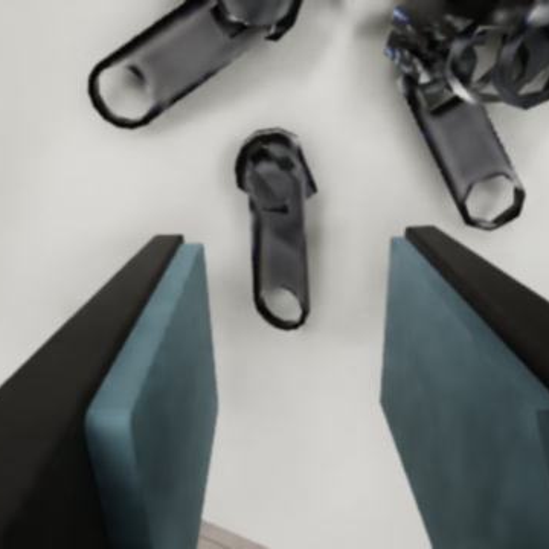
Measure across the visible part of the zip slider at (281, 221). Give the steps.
Actual size ≈ 3.5 cm
Edge pixels: (268, 128), (297, 329)
Size in the image = √((297 − 268)² + (329 − 128)²) = 203 px
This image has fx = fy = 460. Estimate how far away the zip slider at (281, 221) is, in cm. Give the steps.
Depth = focal length × actual size / size in the image = 460 × 3.5 / 203 = 7.9 cm
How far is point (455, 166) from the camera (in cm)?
7.3
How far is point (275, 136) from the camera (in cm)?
7.0
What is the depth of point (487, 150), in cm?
7.2
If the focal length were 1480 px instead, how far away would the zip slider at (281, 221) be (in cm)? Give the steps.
Depth = focal length × actual size / size in the image = 1480 × 3.5 / 203 = 25.5 cm
